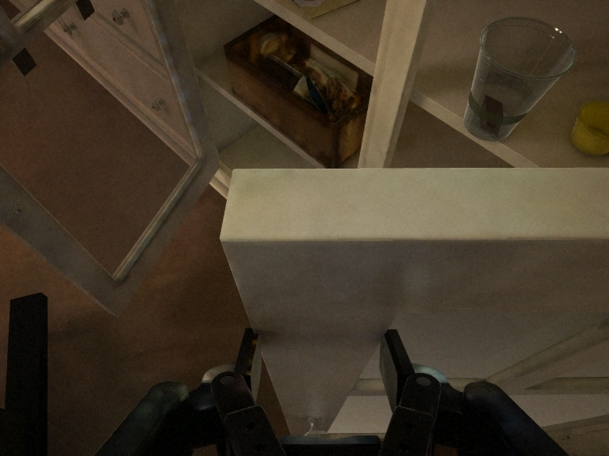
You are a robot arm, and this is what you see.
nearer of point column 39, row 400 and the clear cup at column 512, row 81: clear cup at column 512, row 81
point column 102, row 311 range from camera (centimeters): 112
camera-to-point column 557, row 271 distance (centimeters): 13
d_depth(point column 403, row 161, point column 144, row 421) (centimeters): 70
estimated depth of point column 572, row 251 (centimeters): 12
